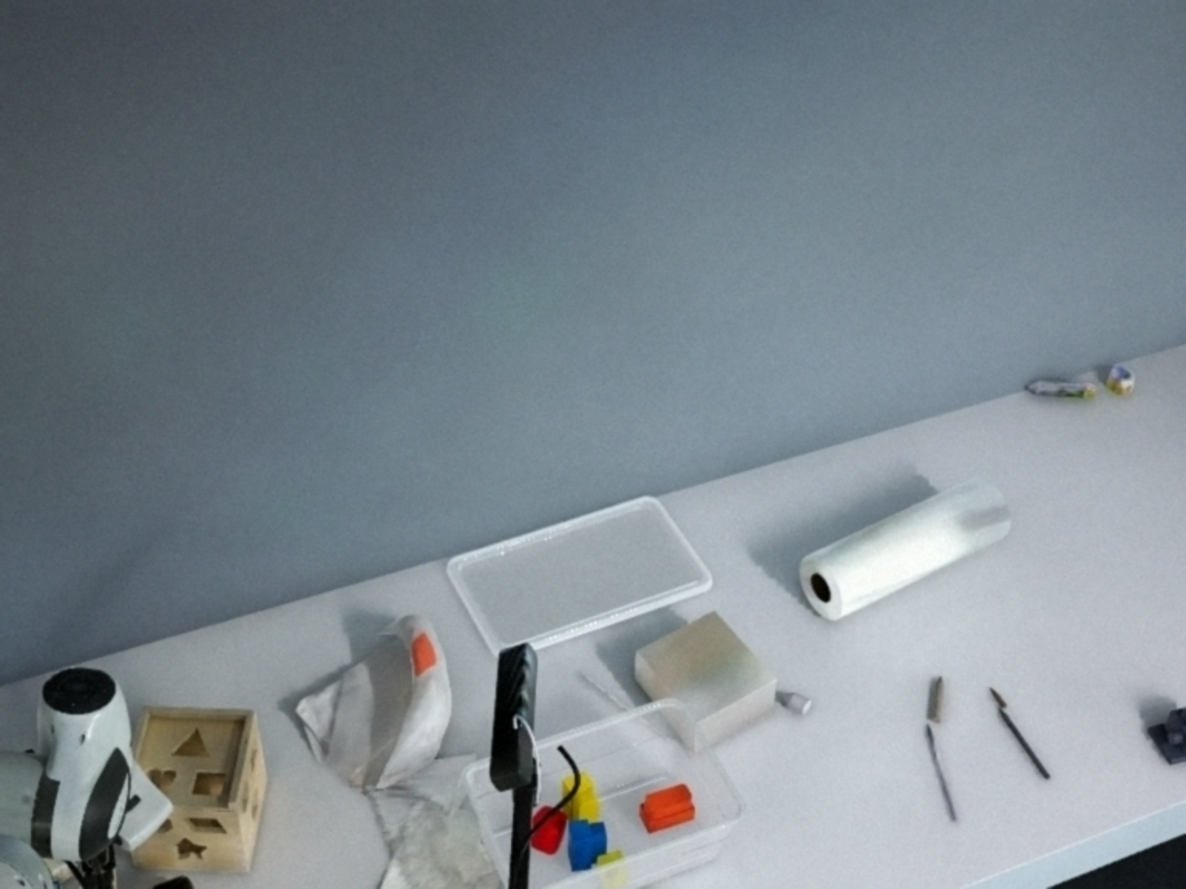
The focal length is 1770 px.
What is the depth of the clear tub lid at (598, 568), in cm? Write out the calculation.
True size ≈ 34.2 cm
Edges: (467, 612), (685, 540)
Apparent size = √((685 − 467)² + (612 − 540)²) = 230 px
Distance = focal length × true size ÷ apparent size = 1770 × 34.2 ÷ 230 = 263.2 cm
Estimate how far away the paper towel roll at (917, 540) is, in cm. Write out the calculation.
True size ≈ 32.6 cm
Edges: (806, 595), (1004, 498)
Apparent size = √((1004 − 806)² + (595 − 498)²) = 220 px
Distance = focal length × true size ÷ apparent size = 1770 × 32.6 ÷ 220 = 262.3 cm
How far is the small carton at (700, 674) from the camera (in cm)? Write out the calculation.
True size ≈ 16.0 cm
Edges: (666, 636), (746, 725)
Apparent size = √((746 − 666)² + (725 − 636)²) = 120 px
Distance = focal length × true size ÷ apparent size = 1770 × 16.0 ÷ 120 = 236.0 cm
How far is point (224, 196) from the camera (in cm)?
201.5
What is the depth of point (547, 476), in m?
2.538
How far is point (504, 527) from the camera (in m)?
2.571
